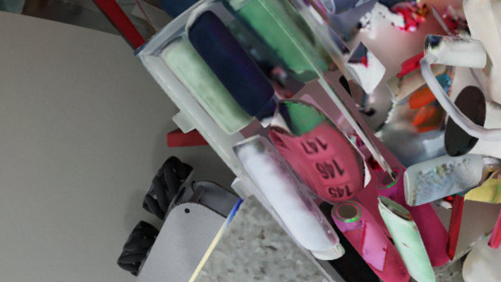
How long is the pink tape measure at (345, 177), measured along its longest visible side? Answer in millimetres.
45 mm

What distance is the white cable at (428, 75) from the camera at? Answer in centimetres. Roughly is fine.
8 cm

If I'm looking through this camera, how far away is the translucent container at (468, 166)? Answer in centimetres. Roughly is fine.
11 cm

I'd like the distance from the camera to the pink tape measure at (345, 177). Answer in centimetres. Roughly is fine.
11 cm

